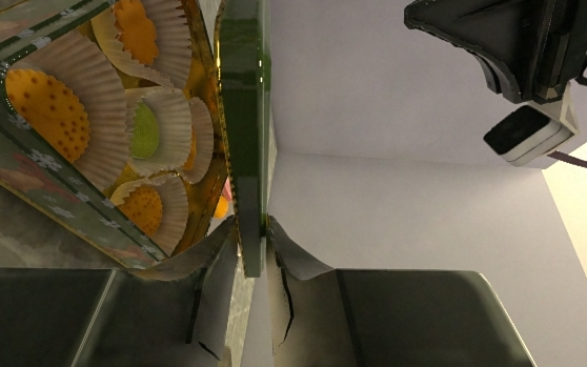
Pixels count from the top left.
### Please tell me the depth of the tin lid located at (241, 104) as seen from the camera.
7.1 cm.

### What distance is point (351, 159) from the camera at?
89.9 cm.

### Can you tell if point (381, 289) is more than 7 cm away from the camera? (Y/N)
N.

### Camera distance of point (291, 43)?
59.7 cm.

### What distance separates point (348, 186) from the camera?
83.9 cm.

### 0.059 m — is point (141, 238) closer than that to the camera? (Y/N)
N.

